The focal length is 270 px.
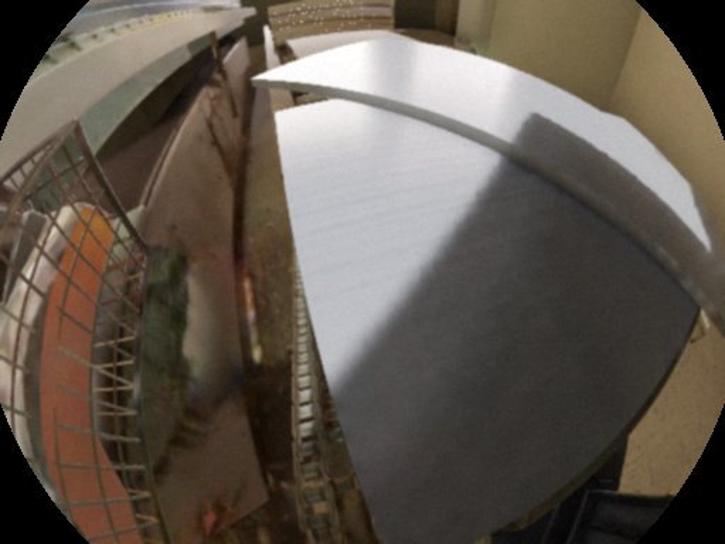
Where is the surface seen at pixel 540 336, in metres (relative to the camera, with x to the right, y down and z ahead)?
(0.058, 0.021, 0.072)

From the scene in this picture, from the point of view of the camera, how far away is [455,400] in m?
0.064

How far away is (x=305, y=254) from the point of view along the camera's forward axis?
91 millimetres

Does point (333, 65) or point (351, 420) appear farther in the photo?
point (333, 65)

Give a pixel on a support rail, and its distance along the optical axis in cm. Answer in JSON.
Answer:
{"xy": [164, 46], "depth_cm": 25.6}

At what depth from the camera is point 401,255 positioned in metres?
0.090

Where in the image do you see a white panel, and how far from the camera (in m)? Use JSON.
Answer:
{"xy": [516, 116], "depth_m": 0.135}

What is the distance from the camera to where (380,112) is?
14.7 cm

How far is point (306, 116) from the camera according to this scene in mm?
148

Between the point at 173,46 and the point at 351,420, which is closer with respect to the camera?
the point at 351,420

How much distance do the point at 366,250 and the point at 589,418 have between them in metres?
0.099

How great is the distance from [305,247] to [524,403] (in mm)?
89

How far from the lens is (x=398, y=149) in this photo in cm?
12.3

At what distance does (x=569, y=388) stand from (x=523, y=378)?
2.0 cm

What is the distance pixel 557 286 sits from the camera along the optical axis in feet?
0.266

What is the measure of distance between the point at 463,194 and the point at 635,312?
9.8 centimetres

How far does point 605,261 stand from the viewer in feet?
0.283

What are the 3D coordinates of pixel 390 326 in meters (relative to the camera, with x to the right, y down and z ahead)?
(0.008, 0.016, 0.077)

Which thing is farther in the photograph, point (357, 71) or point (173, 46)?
point (173, 46)
